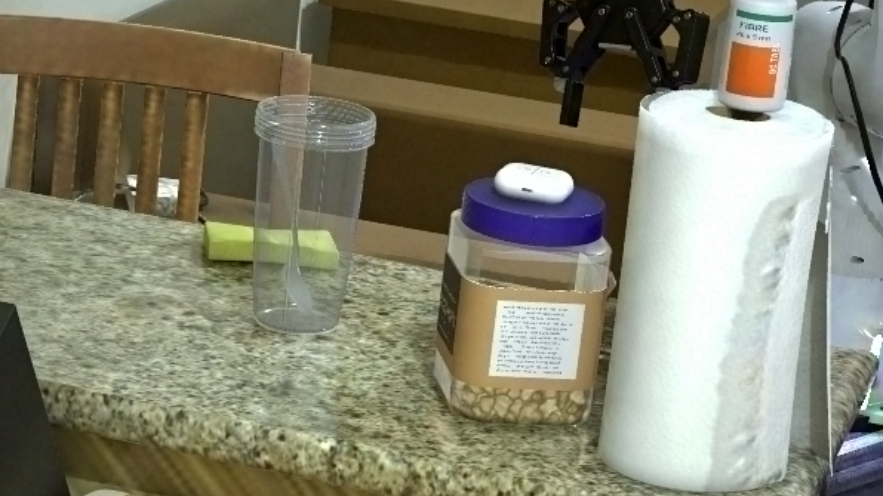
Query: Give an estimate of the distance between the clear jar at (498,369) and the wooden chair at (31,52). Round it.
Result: Approximately 1.0 m.
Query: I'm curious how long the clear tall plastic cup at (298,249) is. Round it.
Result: It measures roughly 0.2 m.
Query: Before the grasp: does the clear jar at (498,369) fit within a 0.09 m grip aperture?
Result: No
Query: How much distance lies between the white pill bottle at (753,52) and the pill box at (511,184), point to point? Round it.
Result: It comes to 0.2 m.
